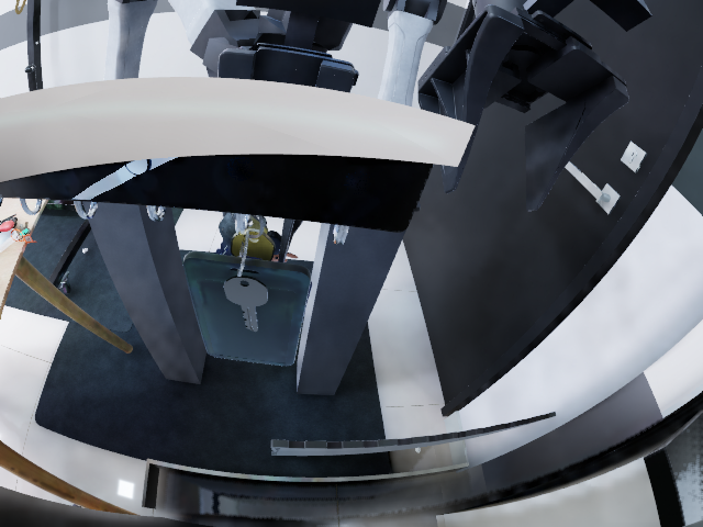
The depth of the foam mat near (387,443) is 465mm.
Of the two, point (119,65) and point (9,354), the farther is point (9,354).
By my estimate, point (646,170) is 432mm from the camera.
Of the two, point (441,188) and point (677,302), the farther is point (441,188).
The 3D distance between point (677,302) and the foam mat near (387,443) comes to 588mm.
Measured from the camera, point (154,286) is 632mm away.
